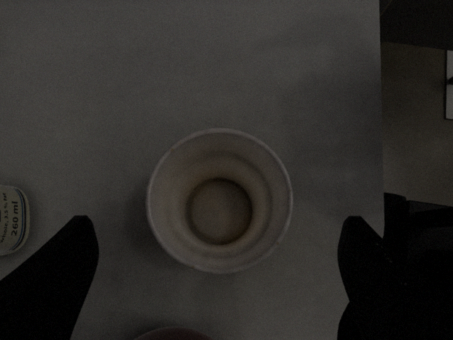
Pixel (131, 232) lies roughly 5.3 inches from the fingertips.
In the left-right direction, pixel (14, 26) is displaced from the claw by 6.6 inches left.
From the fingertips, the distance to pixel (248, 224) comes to 4.6 inches.
